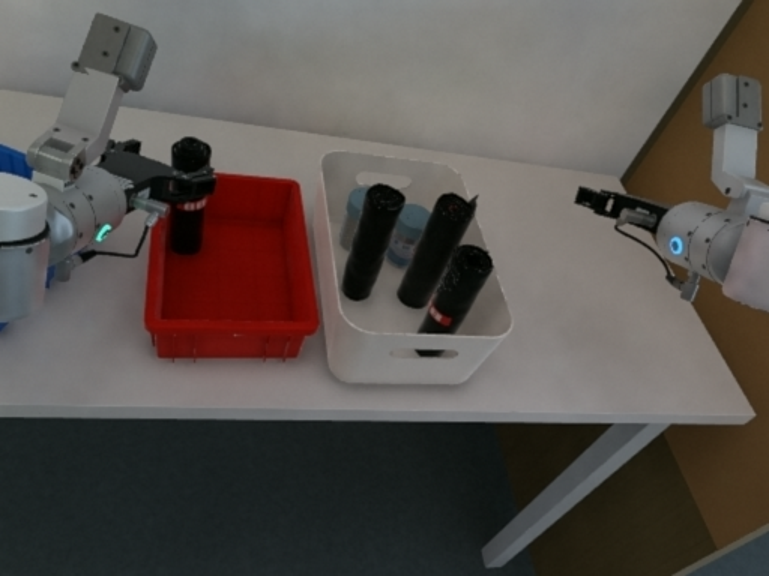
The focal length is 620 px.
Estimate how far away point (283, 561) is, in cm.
127.0
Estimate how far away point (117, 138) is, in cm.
87.5
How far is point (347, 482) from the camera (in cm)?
142.0
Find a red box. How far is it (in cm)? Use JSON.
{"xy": [245, 278], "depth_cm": 76.1}
